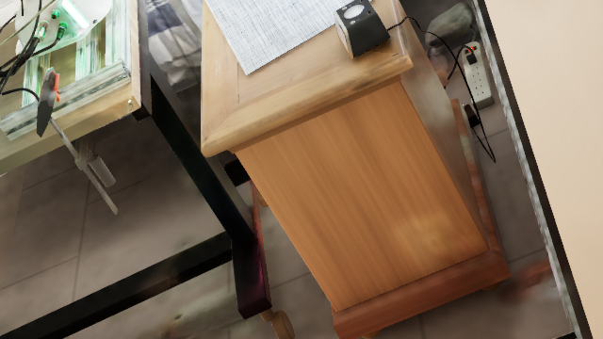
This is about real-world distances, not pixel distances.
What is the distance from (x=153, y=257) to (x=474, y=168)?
949mm

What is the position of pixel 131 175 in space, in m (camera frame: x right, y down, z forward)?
(-0.484, 0.017, 3.920)

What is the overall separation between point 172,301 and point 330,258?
2.310 ft

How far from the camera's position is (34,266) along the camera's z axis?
12.428ft

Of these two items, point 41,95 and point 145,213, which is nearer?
point 41,95

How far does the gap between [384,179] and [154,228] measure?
1130mm

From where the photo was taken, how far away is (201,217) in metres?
3.593

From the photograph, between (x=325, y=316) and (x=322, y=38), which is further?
(x=325, y=316)

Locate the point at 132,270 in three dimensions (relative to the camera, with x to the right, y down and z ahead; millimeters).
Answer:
(-436, 261, 3551)

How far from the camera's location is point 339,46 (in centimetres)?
261.0

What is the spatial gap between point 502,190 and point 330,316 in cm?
48.3

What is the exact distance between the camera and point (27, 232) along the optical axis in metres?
3.949

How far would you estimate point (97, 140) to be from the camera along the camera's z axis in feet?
13.688

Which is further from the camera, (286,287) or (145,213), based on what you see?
(145,213)

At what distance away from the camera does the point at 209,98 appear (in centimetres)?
268.6

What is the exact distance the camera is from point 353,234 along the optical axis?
275.6 centimetres

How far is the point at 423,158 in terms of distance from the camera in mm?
2658

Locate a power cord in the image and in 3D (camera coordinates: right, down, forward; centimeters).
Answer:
(476, 121), at (42.3, -11.5, 333.0)
